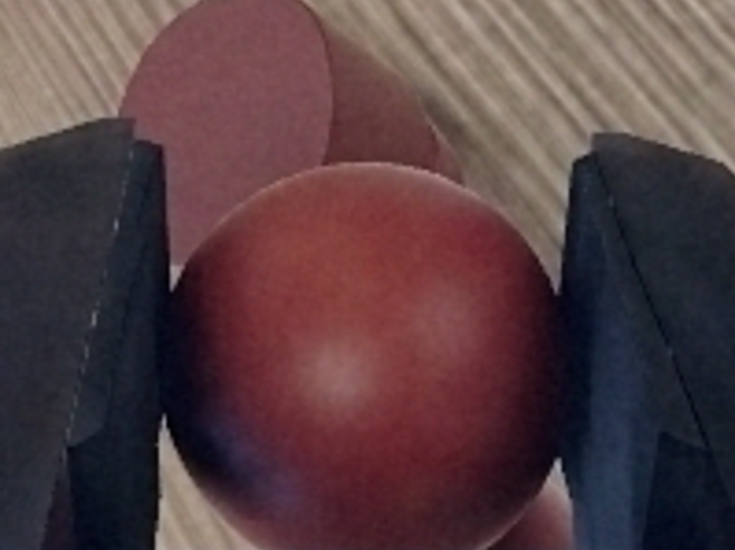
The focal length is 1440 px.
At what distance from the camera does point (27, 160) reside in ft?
0.333

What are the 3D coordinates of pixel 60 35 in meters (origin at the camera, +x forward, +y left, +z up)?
(0.270, 0.058, 0.046)

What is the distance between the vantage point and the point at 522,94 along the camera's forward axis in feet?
0.791

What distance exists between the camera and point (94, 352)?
0.082 meters

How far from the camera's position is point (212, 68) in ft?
0.640

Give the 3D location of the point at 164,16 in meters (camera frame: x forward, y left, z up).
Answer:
(0.264, 0.038, 0.048)

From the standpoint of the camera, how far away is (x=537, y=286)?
0.102m

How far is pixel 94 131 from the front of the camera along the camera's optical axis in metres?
0.105

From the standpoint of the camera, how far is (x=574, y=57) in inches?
9.44

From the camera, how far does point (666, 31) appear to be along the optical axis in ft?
0.775

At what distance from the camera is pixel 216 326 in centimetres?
9.8
